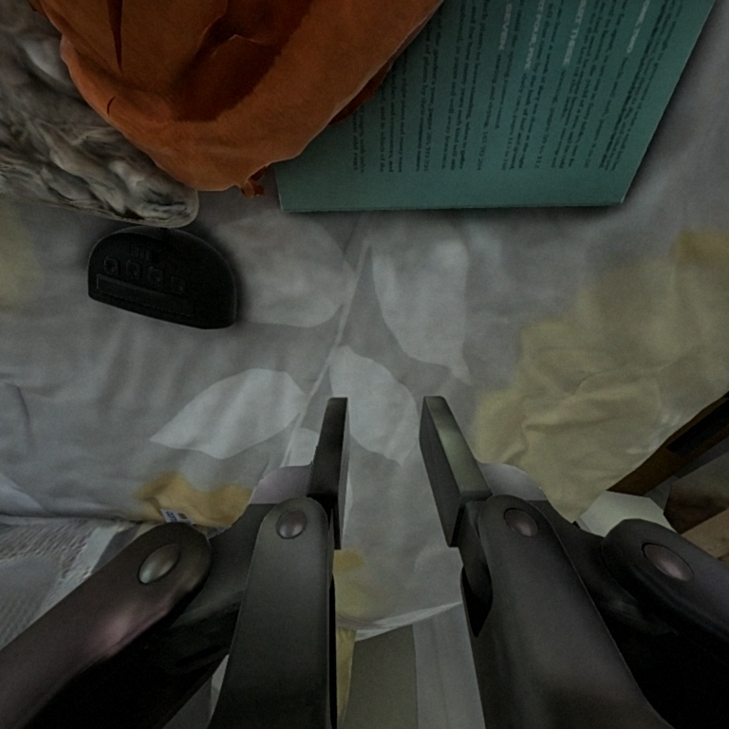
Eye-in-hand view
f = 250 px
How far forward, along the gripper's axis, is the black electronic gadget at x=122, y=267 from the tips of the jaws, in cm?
12.3cm
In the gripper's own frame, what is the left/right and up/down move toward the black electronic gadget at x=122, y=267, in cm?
left by 18.3cm; up by 3.9cm
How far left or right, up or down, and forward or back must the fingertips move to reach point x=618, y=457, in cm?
right by 27.6cm; down by 16.0cm; forward by 13.2cm
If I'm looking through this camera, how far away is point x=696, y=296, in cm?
20.7cm
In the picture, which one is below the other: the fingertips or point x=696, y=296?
the fingertips
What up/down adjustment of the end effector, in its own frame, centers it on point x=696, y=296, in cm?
up by 1.5cm
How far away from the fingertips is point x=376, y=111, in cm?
16.9cm
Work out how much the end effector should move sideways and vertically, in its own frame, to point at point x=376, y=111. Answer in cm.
left by 0.1cm; up by 12.1cm
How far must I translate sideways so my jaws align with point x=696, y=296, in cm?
right by 26.8cm
